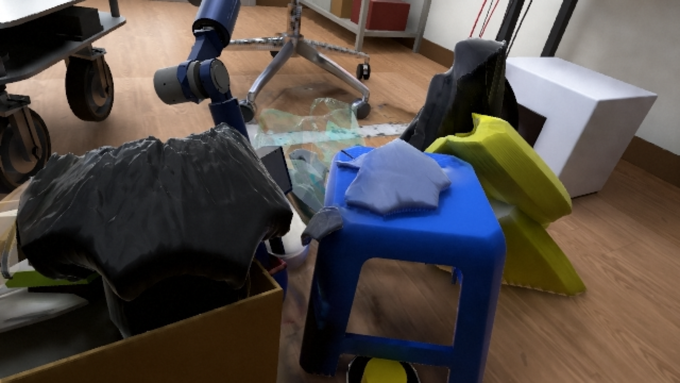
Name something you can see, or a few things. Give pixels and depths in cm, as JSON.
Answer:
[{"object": "crumpled blue-grey sheet", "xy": [390, 171], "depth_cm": 49.9}, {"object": "black plastic bag", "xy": [153, 252], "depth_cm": 29.7}, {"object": "office chair", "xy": [284, 44], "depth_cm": 147.5}, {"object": "blue plastic stool", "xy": [344, 228], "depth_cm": 46.8}]

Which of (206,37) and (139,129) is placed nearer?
(206,37)

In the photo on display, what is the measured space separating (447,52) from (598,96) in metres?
1.31

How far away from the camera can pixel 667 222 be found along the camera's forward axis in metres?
1.09

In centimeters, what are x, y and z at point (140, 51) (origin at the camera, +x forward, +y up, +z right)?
(168.2, 60.4, -86.1)

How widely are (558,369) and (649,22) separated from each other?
4.141 feet

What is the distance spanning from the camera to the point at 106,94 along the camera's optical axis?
1.07 meters

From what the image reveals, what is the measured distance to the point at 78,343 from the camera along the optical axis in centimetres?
36.0

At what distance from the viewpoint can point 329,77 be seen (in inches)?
68.51

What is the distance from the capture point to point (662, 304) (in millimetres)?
811

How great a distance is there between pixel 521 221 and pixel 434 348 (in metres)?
0.29

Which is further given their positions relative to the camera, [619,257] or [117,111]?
[117,111]

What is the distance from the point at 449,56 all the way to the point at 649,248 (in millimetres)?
1436

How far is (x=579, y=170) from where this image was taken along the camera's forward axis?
103.6cm

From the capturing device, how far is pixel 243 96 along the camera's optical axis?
142.8 centimetres

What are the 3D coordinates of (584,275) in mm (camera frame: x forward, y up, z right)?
(857, -184, 539)

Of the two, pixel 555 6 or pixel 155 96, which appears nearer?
pixel 155 96

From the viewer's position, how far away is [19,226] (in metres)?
0.31
